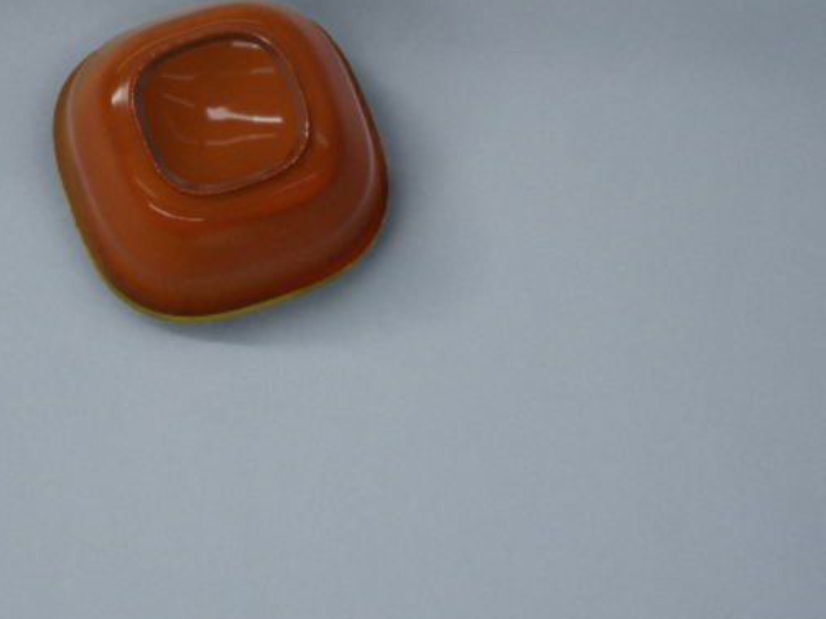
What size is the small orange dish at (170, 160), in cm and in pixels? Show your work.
Physical size ≈ 9.5 cm
Opposite edges: (71, 205), (368, 106)
Size in pixels = √((368 − 71)² + (205 − 106)²) = 313 px
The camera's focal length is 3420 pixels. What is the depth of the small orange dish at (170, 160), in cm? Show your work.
Depth = focal length × physical size / size in pixels = 3420 × 9.5 / 313 = 103.8 cm
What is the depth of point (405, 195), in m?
1.05
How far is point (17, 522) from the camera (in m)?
1.02
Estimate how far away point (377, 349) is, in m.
1.03
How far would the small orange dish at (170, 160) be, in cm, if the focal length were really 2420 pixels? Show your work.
Depth = focal length × physical size / size in pixels = 2420 × 9.5 / 313 = 73.5 cm
